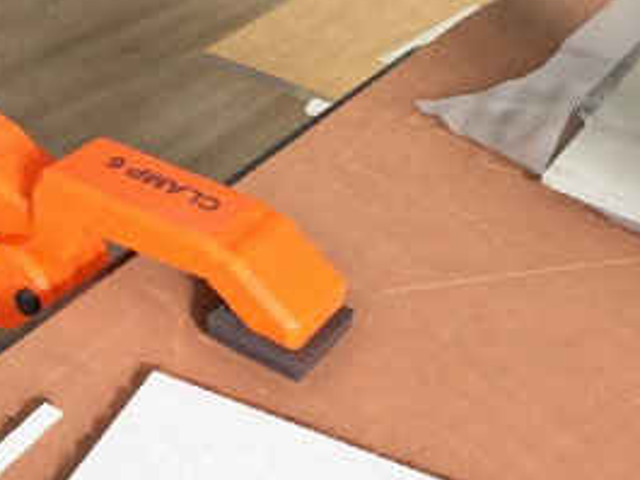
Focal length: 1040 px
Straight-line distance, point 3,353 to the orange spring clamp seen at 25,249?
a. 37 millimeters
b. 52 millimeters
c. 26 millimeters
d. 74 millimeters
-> a
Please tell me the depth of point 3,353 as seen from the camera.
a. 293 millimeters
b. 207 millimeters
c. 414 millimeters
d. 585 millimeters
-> b
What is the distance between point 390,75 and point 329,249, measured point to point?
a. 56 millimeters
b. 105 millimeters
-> b
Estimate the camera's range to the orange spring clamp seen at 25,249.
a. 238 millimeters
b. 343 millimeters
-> a
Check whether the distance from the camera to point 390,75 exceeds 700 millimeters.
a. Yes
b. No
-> b
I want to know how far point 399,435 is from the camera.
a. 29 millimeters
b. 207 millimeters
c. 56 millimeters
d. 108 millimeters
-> b
